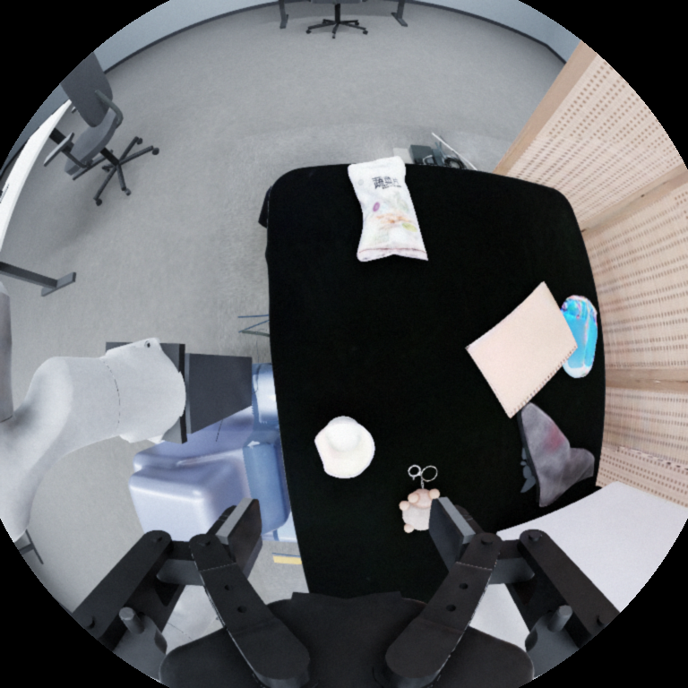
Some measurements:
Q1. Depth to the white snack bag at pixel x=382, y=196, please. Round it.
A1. 39 centimetres, roughly.

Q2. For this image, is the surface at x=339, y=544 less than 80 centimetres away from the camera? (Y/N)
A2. Y.

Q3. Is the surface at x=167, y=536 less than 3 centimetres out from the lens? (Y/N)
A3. N.

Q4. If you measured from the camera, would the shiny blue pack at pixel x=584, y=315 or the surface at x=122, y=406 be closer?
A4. Pretty sure it's the surface at x=122, y=406.

